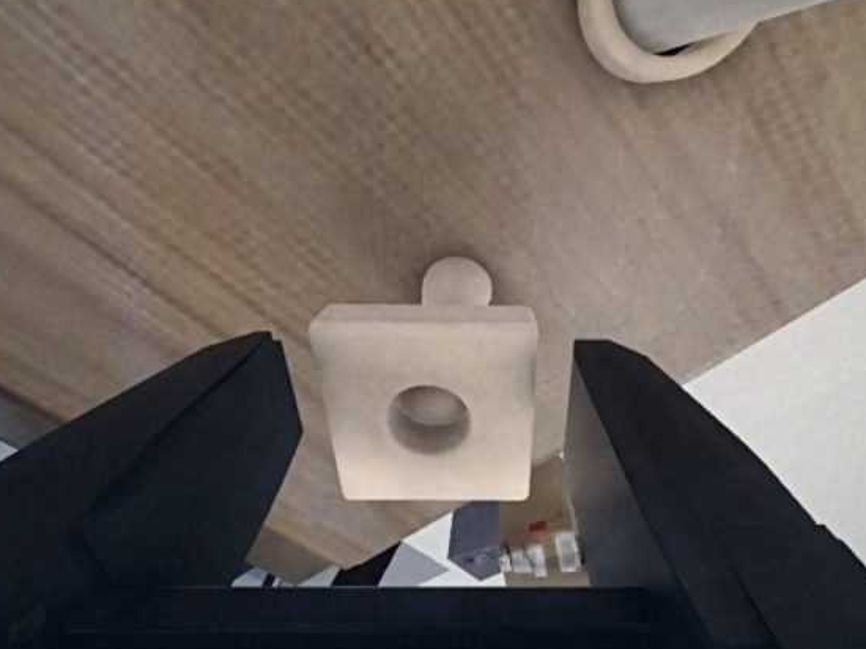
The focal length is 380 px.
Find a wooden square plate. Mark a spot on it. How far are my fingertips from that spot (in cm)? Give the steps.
Where the fingertips would meet: at (431, 392), depth ≈ 7.3 cm
Wooden square plate: at (421, 350), depth ≈ 7.1 cm
Ahead = object depth - fingertip depth = 7.1 - 7.3 = -0.2 cm
Right of the fingertips ≈ -0.2 cm
Down from the fingertips ≈ -0.8 cm
Distance = √(ahead² + right² + down²) = √((-0.2)² + (-0.2)² + (-0.8)²) = 0.8 cm
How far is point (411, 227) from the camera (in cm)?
12.7
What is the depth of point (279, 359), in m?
0.065
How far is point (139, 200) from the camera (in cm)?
12.6
